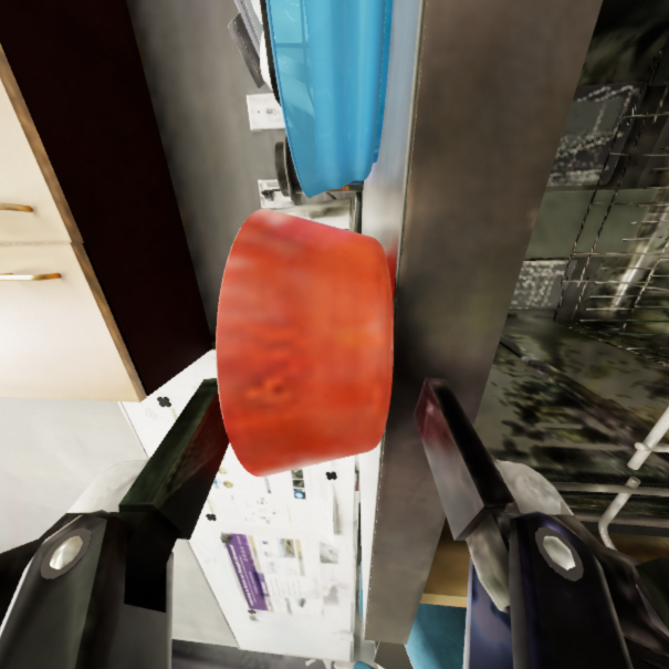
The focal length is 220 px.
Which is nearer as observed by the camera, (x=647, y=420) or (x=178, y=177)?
(x=647, y=420)

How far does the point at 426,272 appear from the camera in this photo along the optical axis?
74 millimetres

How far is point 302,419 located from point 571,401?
0.429 m

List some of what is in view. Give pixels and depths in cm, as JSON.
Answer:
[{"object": "red bowl", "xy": [312, 286], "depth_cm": 6.4}, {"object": "dishwasher dish rack", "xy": [602, 488], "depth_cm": 14.2}, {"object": "blue bowl", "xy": [319, 39], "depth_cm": 9.4}]

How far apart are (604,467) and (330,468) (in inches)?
46.01

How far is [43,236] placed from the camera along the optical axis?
399 millimetres

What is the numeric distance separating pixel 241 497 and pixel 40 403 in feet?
3.948

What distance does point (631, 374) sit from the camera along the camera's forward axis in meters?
0.372

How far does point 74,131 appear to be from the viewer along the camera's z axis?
0.406 m

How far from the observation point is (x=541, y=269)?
1.978ft

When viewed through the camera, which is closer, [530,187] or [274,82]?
[530,187]

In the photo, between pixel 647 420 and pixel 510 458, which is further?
pixel 647 420

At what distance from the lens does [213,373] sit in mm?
1026

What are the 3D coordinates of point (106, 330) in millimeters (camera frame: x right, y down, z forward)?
(-462, -7, 454)

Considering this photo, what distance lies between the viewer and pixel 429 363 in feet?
0.284

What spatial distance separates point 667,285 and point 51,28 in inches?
50.56

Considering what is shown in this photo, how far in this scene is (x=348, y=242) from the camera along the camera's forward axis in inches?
3.04

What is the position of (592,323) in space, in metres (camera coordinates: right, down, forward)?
(0.664, -0.026, 0.581)
